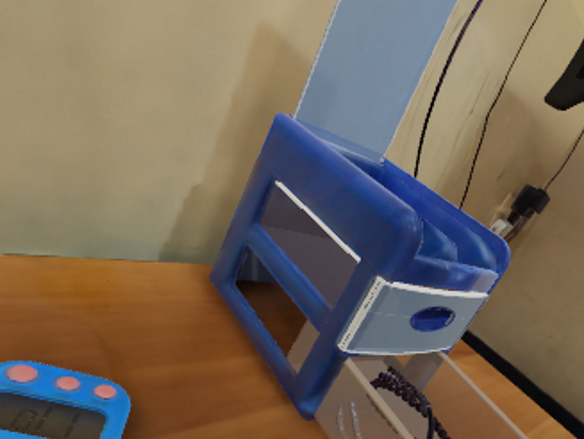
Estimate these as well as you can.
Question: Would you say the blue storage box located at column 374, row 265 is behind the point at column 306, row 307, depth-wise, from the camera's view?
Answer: no

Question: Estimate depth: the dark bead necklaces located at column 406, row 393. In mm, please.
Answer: 356 mm

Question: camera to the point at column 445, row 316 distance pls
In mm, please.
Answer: 323 mm

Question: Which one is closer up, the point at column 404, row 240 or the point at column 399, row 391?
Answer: the point at column 404, row 240

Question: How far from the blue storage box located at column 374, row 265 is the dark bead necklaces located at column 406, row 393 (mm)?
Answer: 151 mm

